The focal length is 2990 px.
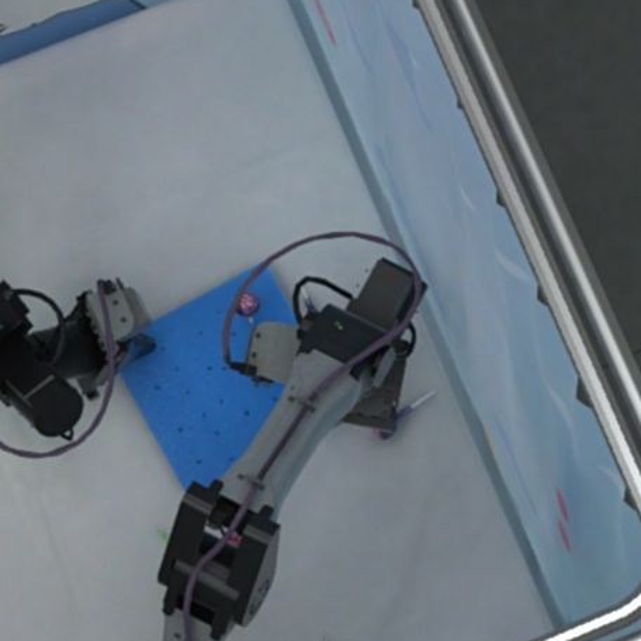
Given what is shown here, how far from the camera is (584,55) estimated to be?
13.239ft

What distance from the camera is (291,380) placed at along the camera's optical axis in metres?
2.762

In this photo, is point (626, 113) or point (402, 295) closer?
point (402, 295)

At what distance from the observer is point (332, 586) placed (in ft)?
10.087

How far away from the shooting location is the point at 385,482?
10.187 ft

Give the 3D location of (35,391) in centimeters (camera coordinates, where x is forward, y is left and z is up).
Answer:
(293.1, 27.9, -7.0)

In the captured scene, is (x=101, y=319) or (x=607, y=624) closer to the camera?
(x=607, y=624)

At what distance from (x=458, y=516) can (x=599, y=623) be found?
3.361ft

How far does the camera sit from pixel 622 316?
3917 mm

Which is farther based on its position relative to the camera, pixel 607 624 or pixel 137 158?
pixel 137 158

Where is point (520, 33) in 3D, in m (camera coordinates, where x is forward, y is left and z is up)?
(4.052, -0.271, 0.388)

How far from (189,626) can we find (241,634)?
1.090 feet

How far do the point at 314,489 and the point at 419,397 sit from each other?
148mm

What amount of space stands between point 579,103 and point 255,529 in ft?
4.866

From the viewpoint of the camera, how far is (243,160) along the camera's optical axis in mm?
3227

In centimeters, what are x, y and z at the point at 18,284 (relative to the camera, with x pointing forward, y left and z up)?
(320.2, 32.3, 3.8)

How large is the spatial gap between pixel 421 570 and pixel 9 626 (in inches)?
16.90

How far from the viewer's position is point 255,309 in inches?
121.94

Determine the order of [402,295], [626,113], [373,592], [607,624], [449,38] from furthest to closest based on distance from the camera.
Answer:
[626,113] → [373,592] → [402,295] → [449,38] → [607,624]

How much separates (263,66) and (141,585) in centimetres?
58.9

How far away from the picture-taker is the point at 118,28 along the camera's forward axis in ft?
10.781

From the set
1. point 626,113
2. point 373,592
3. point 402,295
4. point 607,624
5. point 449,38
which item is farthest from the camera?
point 626,113

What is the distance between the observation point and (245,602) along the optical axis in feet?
8.870
